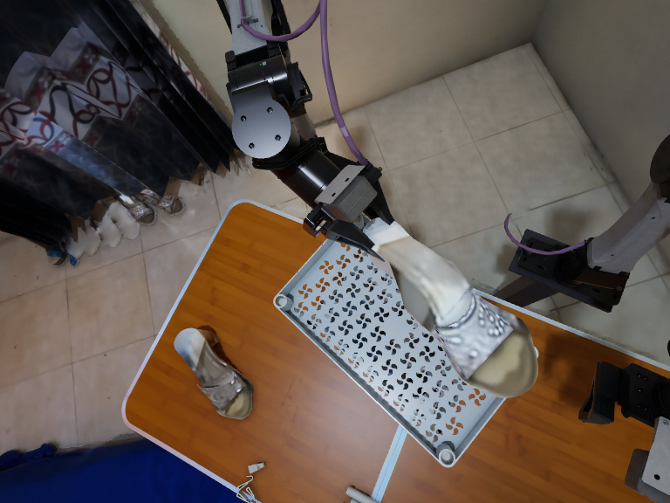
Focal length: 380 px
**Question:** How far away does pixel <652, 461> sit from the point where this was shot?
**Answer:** Approximately 14.8 inches.

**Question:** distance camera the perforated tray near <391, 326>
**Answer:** Approximately 22.1 inches.

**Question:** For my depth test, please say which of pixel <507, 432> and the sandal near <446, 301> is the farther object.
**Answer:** Pixel <507, 432>.

